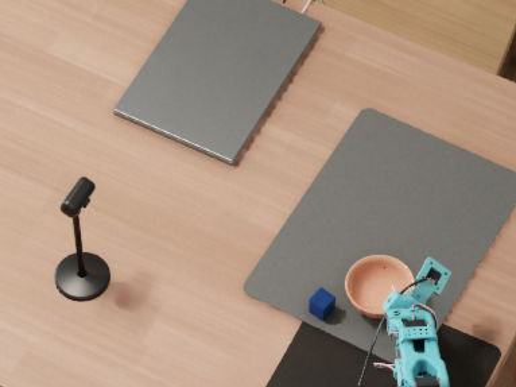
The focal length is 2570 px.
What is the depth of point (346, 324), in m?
3.827
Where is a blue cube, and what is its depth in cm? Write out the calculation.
Pixel: (321, 302)
Edge pixels: (313, 314), (331, 293)
Size in pixels = sqrt((331 - 313)^2 + (314 - 293)^2) = 28 px
True size: about 4.1 cm
Depth = focal length * true size / size in pixels = 2570 * 4.1 / 28 = 376.3 cm
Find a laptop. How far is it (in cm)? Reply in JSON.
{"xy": [205, 113], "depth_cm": 400.7}
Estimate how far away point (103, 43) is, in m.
4.093
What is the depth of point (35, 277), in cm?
386.1
